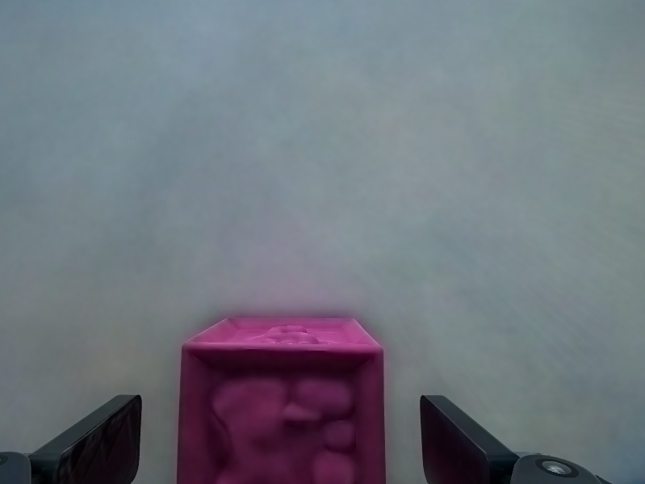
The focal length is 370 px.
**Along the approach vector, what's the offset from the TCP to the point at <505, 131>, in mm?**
37

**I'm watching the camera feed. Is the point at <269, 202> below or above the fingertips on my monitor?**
Above

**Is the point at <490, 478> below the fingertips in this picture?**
Yep

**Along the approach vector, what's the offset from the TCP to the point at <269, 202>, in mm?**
37

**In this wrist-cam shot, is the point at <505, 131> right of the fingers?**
Yep

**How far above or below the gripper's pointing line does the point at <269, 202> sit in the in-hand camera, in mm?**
up: 75

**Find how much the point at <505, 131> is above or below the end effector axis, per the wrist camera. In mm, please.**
up: 106

